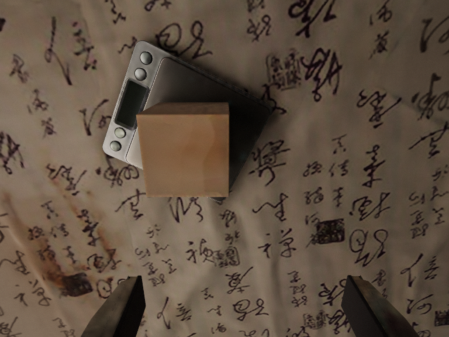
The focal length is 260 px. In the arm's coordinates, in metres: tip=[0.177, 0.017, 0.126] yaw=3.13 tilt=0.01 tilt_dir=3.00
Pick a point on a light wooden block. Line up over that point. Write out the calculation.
Light wooden block: pixel (182, 141)
Spot straight below the gripper: (233, 180)
Gap right in the picture ~ -0.037 m
Gap up in the picture ~ 0.054 m
Picture right, in the arm's axes = (cos(yaw), sin(yaw)) = (cos(3.13), sin(3.13)) = (-1.000, 0.012)
Picture up, in the arm's axes = (-sin(yaw), cos(yaw)) = (-0.012, -1.000)
Move = gap right * picture right + gap up * picture up = -0.037 * (-1.000, 0.012) + 0.054 * (-0.012, -1.000) = (0.036, -0.054) m
Target = tip + move = (0.177, 0.017) + (0.036, -0.054) = (0.213, -0.037) m
Distance to move = sqrt(0.036**2 + (-0.054)**2) = 0.065 m
Lined up before the move (within 0.02 m)? 0.065 >= 0.02, so no
